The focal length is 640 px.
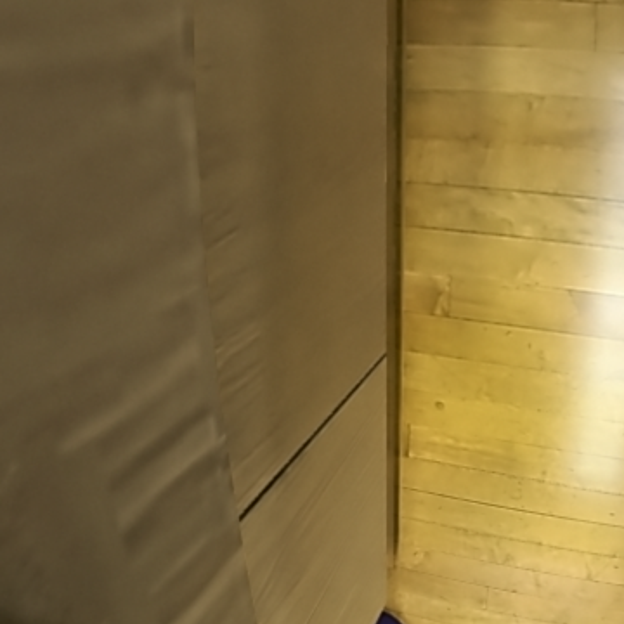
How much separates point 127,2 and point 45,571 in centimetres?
8.9

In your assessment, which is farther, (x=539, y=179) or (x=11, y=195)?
(x=539, y=179)

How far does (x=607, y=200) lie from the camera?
67.5 centimetres

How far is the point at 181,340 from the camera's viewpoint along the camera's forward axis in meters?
0.12

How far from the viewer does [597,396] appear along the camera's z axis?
759 millimetres

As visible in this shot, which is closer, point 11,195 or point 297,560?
point 11,195

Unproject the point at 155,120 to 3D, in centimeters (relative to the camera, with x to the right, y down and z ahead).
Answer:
(-2.7, -3.2, 10.2)

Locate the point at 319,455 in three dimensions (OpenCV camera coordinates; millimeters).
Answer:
(6, 140, 617)

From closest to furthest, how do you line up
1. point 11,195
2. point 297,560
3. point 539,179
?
point 11,195 → point 297,560 → point 539,179

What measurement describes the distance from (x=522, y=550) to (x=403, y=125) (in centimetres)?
64.6

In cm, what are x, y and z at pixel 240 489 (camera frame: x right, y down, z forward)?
(-5.8, 13.8, 48.4)

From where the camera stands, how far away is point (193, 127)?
11.1 cm

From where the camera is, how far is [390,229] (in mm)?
813

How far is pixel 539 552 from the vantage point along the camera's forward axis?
2.881 ft

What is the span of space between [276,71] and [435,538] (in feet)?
2.52

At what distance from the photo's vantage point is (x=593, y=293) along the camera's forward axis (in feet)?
2.36

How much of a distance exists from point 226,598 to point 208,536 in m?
0.02

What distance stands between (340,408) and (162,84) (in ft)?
1.87

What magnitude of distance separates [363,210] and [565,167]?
253mm

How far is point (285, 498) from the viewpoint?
557mm

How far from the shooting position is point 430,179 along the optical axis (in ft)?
2.51

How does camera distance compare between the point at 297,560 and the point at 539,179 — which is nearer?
the point at 297,560

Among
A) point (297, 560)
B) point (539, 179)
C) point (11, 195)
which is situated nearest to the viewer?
point (11, 195)
